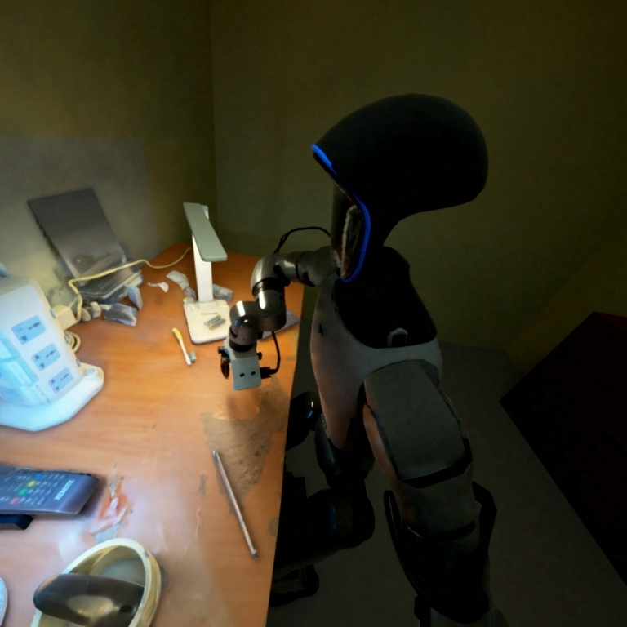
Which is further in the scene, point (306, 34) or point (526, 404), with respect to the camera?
point (526, 404)

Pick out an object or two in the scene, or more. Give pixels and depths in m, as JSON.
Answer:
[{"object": "folding desk lamp", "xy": [201, 332], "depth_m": 0.664}, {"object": "coiled cable", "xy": [104, 273], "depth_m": 0.669}, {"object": "thin metal rod", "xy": [235, 506], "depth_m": 0.389}, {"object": "dark grey remote", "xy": [73, 495], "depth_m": 0.345}]

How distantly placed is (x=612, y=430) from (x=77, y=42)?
2.314 m

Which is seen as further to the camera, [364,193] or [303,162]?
[303,162]

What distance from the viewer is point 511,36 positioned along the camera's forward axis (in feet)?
3.698

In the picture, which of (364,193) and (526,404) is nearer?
(364,193)

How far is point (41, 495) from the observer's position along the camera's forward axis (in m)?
0.333

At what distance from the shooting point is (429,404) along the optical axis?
0.210 metres

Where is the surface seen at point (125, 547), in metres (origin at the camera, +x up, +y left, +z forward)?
(-0.286, 0.230, 0.298)

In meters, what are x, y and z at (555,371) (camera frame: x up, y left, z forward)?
(-0.330, -1.387, 1.393)

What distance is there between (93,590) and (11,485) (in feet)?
0.656

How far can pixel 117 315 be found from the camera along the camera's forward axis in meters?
0.662

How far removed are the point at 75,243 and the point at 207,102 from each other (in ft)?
3.544

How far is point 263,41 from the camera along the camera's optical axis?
3.779 feet

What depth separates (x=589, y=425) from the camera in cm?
120.6

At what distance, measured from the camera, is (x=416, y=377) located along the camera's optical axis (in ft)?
0.743

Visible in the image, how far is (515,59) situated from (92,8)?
168.5cm

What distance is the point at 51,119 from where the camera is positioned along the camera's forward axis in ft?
1.747
